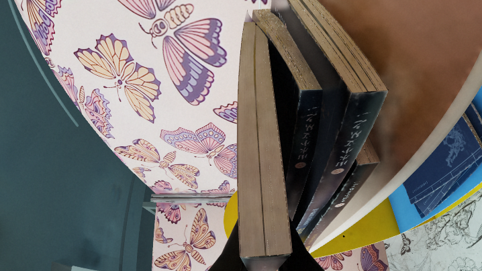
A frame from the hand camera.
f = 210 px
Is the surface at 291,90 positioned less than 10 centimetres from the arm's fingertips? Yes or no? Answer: yes
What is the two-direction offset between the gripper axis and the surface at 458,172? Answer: right: 27.8 centimetres / down: 6.1 centimetres
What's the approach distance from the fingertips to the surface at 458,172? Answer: 7.2 centimetres
